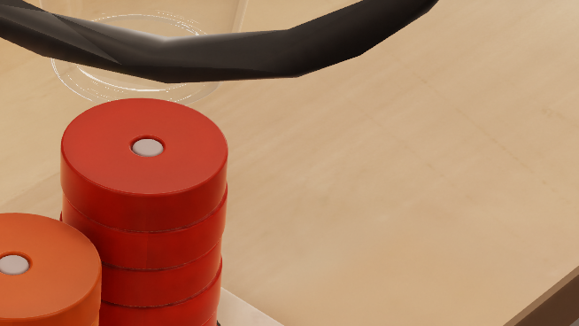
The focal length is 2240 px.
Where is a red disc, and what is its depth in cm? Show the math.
Pixel: (92, 155)
Edge pixels: (60, 158), (226, 170)
Size in the image = √((226 − 60)² + (170 − 158)²) = 166 px
Actual size ≈ 3.6 cm
Distance = focal length × actual size ÷ size in the image = 2240 × 3.6 ÷ 166 = 48.6 cm
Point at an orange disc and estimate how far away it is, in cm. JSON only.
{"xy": [33, 299], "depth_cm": 46.5}
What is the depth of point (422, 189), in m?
0.594
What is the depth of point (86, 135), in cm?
49.4
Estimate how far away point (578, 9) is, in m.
0.670
